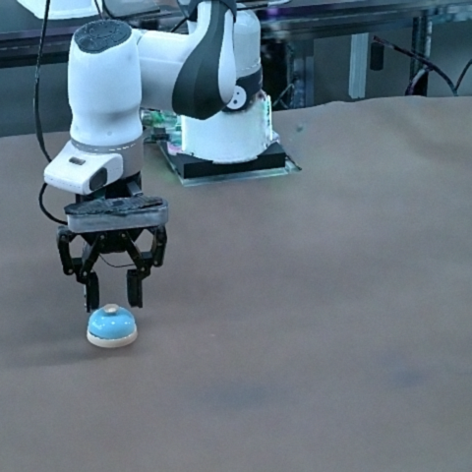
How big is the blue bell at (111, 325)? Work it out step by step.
Real span ≈ 6.1 cm
Opposite edges: (88, 325), (135, 325)
Span in pixels = 135 − 88 = 47 px
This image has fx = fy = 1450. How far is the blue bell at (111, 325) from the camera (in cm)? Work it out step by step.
Depth = focal length × real span ÷ span in pixels = 1450 × 6.1 ÷ 47 = 188.2 cm
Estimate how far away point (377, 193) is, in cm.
226.6
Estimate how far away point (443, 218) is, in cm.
218.3
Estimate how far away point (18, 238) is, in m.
2.143
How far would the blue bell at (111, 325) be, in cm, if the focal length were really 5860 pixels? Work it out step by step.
Depth = focal length × real span ÷ span in pixels = 5860 × 6.1 ÷ 47 = 760.6 cm
